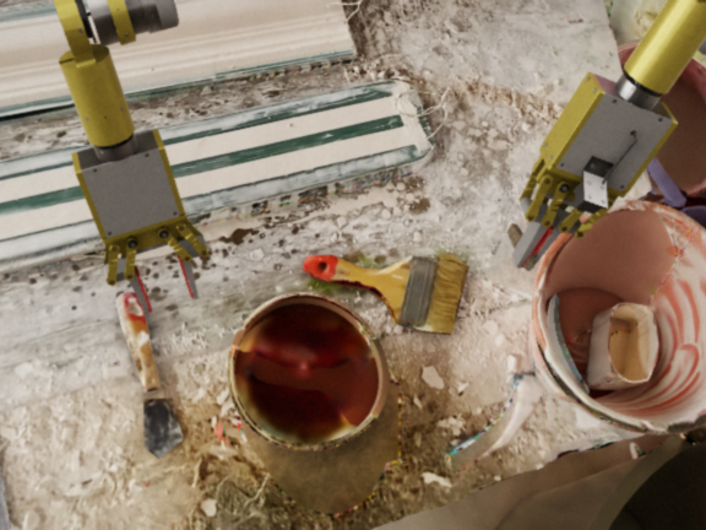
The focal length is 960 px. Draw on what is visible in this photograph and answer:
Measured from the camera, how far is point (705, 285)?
3.804 ft

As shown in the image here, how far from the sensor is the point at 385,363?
1.171 m

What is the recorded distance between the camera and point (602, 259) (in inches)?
47.80

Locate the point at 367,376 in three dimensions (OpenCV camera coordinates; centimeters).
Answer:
(1.8, 13.7, 118.5)

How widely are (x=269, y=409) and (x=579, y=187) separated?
46.3 cm

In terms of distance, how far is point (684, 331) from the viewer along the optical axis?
3.897 feet

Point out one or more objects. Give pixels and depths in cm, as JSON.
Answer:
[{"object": "putty knife", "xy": [139, 328], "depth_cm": 115.4}, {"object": "narrow molding strip", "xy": [223, 158], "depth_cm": 123.4}, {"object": "yellow paint brush", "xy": [433, 303], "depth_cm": 122.6}]

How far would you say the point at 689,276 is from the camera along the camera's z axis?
46.32 inches

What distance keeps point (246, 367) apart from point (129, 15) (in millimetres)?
454

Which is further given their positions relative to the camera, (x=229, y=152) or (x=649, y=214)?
(x=229, y=152)

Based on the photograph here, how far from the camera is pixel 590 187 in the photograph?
919mm

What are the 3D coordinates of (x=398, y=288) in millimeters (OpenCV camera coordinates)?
(59, 31, 1226)

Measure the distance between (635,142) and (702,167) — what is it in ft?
3.352

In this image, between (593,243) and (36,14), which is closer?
(593,243)

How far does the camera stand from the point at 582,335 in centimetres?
124.2

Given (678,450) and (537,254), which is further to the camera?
(678,450)

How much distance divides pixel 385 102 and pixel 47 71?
43.8 centimetres

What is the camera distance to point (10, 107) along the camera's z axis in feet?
3.982
